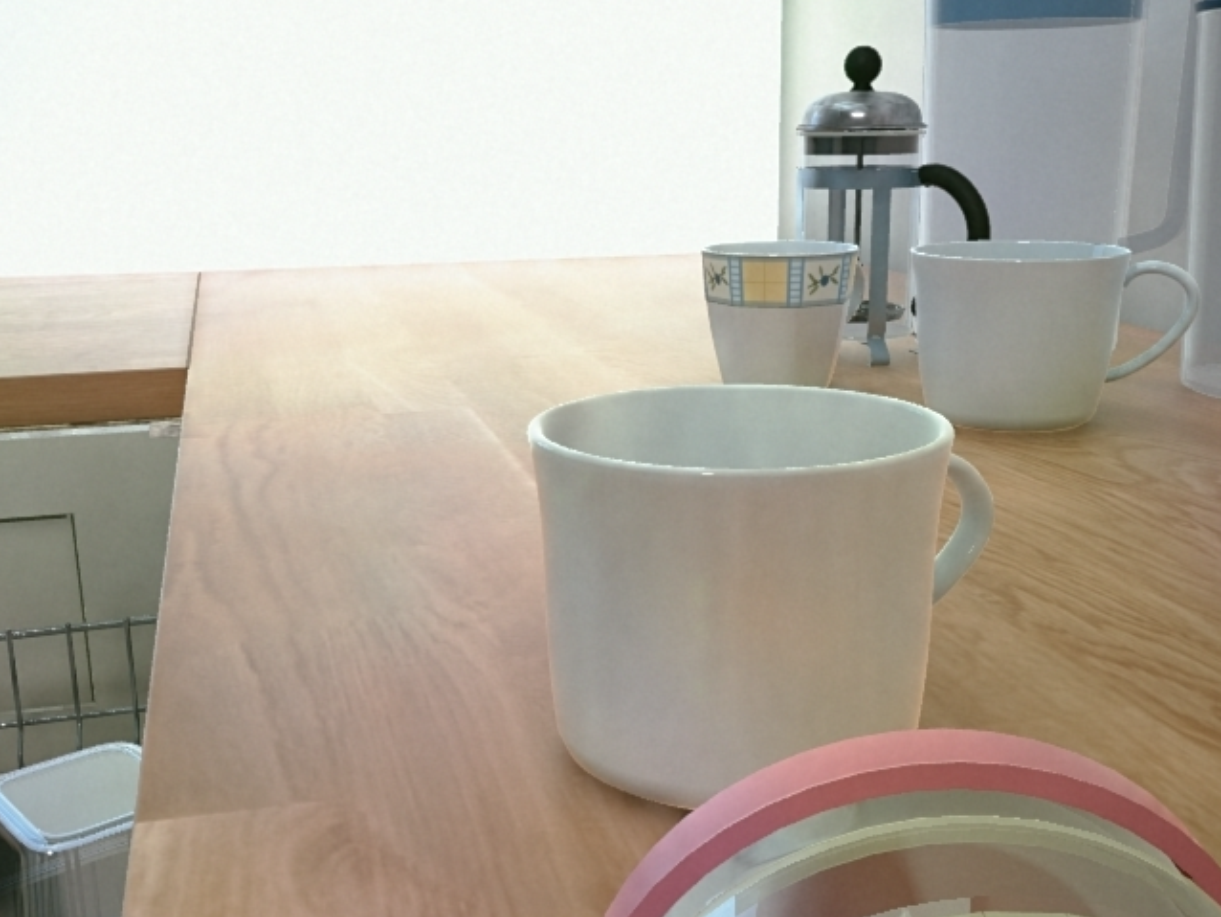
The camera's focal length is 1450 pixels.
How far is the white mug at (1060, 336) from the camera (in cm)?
66.5
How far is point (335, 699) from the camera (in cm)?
39.0
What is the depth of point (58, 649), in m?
0.923
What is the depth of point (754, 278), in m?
0.746
